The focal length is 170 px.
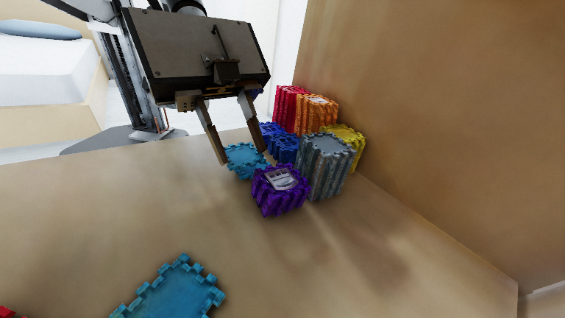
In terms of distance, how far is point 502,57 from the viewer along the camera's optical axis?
14.6 cm

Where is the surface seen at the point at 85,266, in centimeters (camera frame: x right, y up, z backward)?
(-14.6, -8.0, -12.7)

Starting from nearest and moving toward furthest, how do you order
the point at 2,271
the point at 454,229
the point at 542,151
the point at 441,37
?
the point at 2,271
the point at 542,151
the point at 441,37
the point at 454,229

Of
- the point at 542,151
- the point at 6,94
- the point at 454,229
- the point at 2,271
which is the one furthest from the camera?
the point at 6,94

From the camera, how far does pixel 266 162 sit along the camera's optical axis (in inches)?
10.09

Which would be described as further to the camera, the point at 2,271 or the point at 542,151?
the point at 542,151

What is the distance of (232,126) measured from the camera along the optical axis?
2.030 meters

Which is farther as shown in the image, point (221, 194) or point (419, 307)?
point (221, 194)

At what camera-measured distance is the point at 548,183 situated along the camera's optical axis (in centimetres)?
14.3

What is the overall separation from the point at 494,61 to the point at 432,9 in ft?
0.252

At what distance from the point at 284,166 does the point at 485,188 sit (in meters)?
0.207

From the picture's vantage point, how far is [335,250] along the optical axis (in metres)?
0.167

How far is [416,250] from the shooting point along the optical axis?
0.181 m

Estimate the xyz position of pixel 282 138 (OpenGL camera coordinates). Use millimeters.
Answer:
(-1, 34, -281)

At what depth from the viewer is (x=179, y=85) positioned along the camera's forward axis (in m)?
0.184

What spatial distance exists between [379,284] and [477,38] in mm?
235

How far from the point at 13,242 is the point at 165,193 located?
10.0 centimetres

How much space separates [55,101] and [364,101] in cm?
193.5

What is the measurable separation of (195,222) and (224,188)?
52mm

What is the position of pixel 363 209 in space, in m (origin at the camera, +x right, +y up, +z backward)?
(0.103, -0.064, -0.217)

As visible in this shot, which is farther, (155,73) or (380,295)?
(155,73)

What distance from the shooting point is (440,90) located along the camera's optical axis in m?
0.181

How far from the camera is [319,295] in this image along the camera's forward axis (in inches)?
5.33
